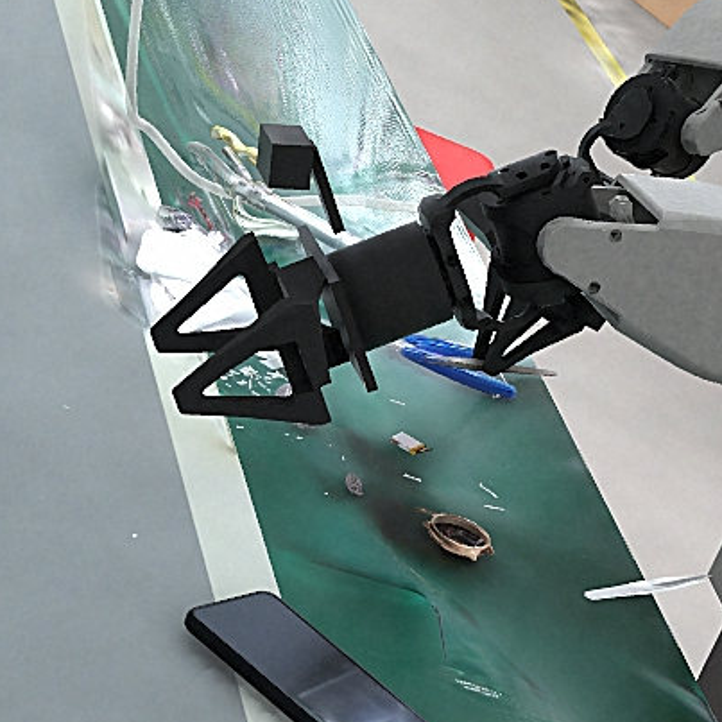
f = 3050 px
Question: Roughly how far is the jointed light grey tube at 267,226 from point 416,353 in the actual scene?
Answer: 20 centimeters

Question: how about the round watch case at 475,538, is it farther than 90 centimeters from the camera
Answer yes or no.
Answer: yes

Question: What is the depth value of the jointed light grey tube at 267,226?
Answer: 245 centimeters

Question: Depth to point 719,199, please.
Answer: 167 centimeters

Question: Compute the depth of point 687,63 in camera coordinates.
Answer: 223 centimeters

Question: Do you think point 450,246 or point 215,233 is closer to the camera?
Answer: point 450,246

